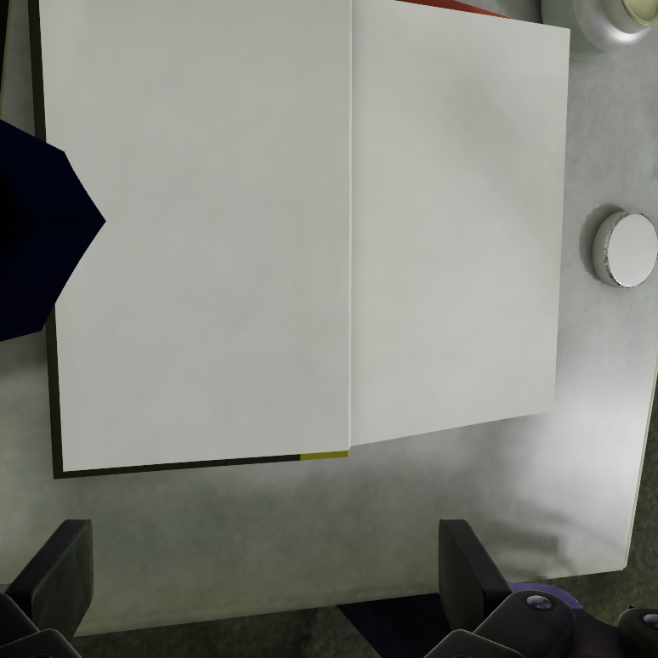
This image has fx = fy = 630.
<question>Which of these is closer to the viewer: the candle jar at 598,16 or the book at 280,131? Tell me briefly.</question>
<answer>It looks like the book is nearer.</answer>
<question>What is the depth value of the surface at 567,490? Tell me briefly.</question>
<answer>About 56 centimeters.</answer>
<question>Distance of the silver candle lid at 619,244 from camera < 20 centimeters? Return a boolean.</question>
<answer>False</answer>
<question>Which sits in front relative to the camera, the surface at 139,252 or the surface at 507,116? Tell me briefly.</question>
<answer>The surface at 139,252, by the look of it.</answer>
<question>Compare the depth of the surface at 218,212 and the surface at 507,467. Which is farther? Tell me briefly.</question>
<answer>It's the surface at 507,467.</answer>
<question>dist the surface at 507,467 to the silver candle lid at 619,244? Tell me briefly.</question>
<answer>My estimate is 20 centimeters.</answer>
